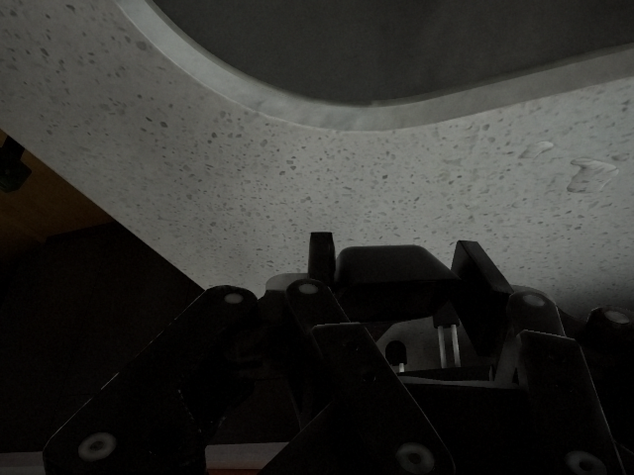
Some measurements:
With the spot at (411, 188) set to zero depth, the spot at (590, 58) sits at -5.2 cm.
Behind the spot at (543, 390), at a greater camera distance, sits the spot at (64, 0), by 9.1 cm.
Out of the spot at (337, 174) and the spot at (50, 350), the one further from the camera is the spot at (50, 350).
